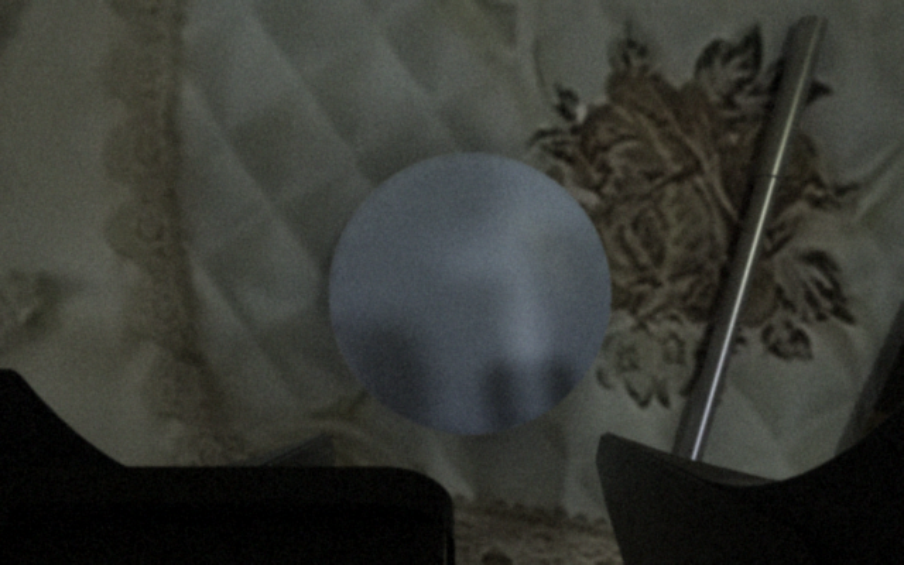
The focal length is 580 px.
Euclidean distance, fingertips → the slim silver pen at pixel column 718, row 349? Answer in cm. 8.3
left or right to line up w/ the spot at column 841, row 60? right
tcp to the spot at column 339, row 93 along the approach axis, how far
Answer in cm. 8.0
how much further does the gripper need to advance to be level with the spot at column 841, row 60
Answer in cm. 8.5
lateral delta fingertips to the spot at column 270, row 55
Answer in cm. Positive means right. -6.3
